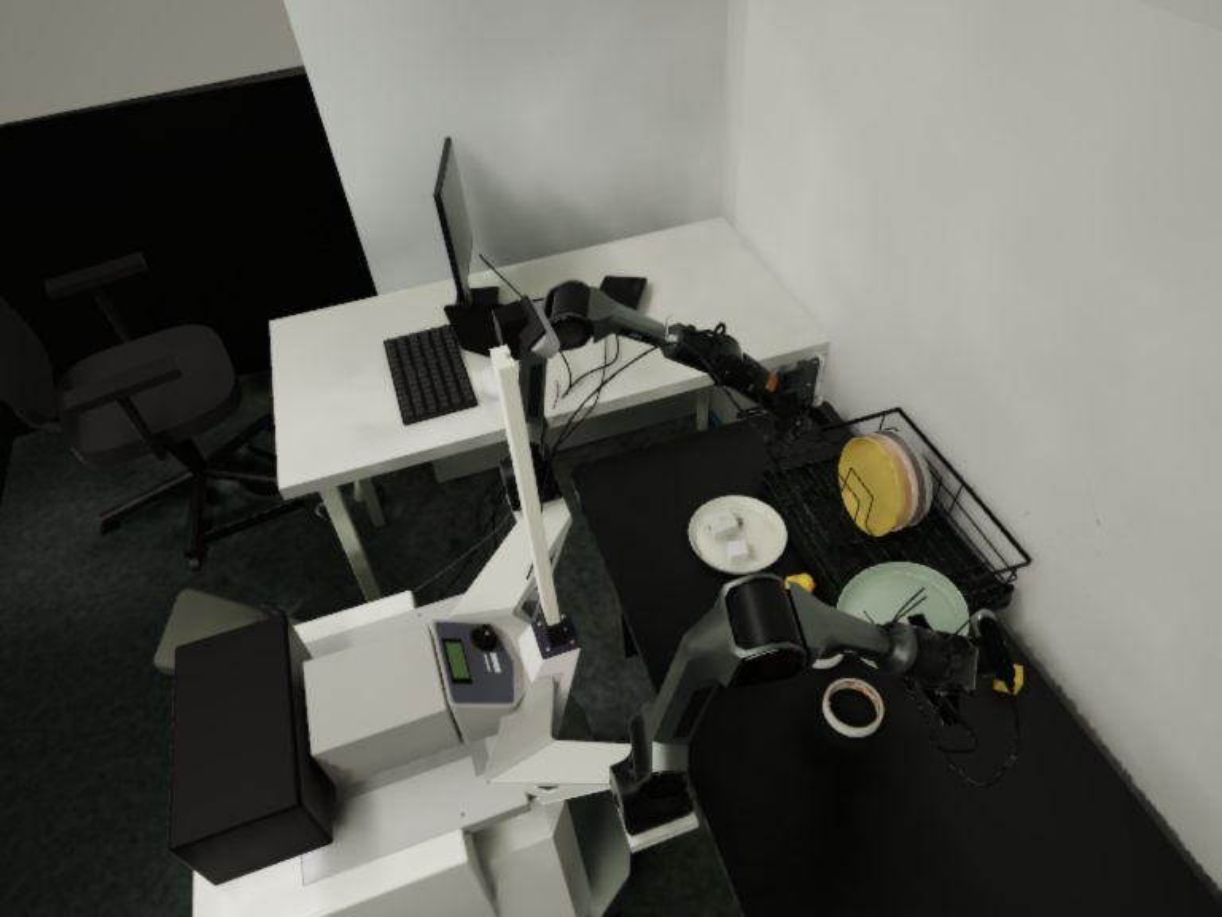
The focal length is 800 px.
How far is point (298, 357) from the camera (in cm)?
185.7
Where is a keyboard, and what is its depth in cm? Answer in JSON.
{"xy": [419, 365], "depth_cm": 177.9}
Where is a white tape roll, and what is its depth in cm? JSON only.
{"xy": [852, 733], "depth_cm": 124.7}
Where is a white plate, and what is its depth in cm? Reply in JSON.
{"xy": [761, 522], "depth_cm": 155.5}
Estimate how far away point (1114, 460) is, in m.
1.105
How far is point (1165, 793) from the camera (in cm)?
118.2
